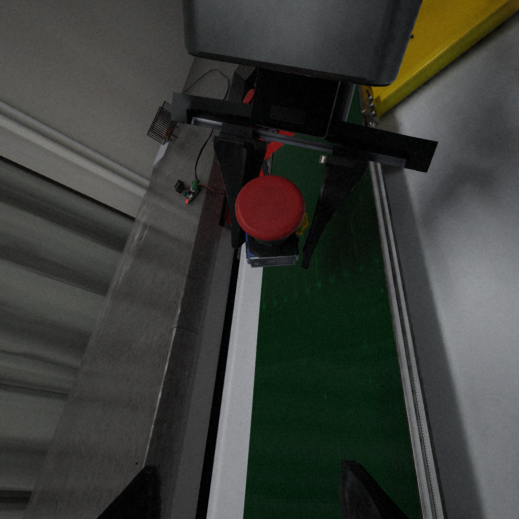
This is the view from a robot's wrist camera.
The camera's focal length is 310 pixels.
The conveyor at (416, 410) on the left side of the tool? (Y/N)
N
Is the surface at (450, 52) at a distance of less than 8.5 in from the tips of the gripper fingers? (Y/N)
N
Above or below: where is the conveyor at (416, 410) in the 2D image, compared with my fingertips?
The conveyor at (416, 410) appears above the fingertips in the 2D image.
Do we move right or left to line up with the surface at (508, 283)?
I'd say right.
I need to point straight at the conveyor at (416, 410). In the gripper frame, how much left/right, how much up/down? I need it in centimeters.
Move 9.6 cm right and 2.3 cm down.
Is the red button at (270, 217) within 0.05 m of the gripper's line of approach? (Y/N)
N
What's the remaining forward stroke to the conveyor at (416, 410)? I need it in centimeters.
Roughly 8.2 cm.
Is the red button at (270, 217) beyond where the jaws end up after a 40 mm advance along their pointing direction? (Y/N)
Y
